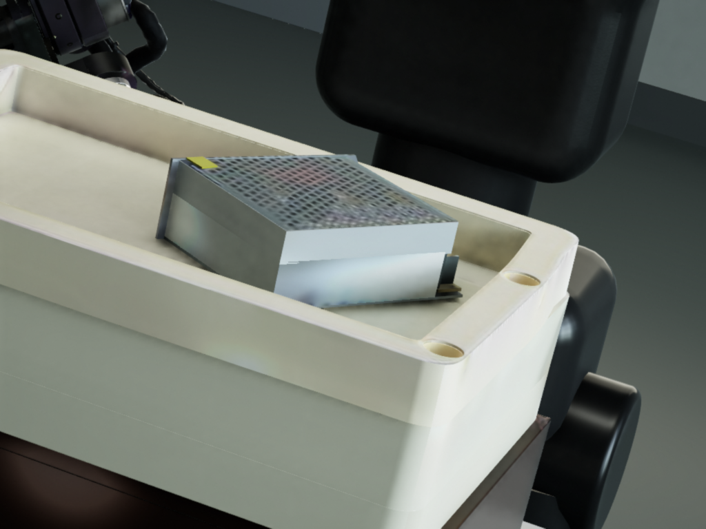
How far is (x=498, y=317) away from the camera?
1.190 meters

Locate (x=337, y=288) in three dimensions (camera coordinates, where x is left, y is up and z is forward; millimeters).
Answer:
(7, -12, 1223)

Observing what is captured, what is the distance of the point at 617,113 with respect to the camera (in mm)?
1860

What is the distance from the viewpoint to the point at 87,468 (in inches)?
46.82

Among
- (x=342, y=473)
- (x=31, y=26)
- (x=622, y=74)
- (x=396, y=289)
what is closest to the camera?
(x=342, y=473)

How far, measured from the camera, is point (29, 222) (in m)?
1.166

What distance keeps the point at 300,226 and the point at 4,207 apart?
137 millimetres

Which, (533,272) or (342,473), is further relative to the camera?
(533,272)

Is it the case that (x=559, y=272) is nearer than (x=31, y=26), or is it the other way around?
(x=559, y=272)

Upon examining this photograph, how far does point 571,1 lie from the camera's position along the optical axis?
1.789m

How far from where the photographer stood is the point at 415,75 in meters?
1.837

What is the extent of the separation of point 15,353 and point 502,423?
24.7cm

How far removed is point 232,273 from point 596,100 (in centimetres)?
64.6

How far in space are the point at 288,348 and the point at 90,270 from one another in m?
0.097

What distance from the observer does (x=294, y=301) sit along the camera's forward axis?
1148mm

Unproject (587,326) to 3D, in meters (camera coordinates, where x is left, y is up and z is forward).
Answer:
(-0.171, -0.045, 1.881)

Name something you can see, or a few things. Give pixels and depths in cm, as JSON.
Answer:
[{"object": "silver metal power supply", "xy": [362, 220], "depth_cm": 122.5}]

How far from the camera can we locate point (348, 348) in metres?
1.124
